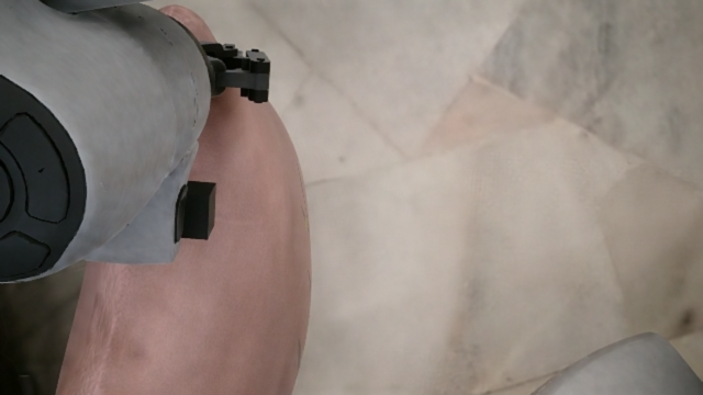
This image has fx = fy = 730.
Looking through the camera, pixel (358, 6) is about 83.7 cm away.
Looking through the camera, pixel (357, 145) is about 82.1 cm away.
Looking through the camera, pixel (111, 272) is about 49.2 cm away.
Looking through the camera, pixel (163, 44) is about 31.0 cm away.
Looking through the camera, pixel (538, 260) is about 83.6 cm away.
Looking through the camera, pixel (521, 261) is about 83.3 cm away.
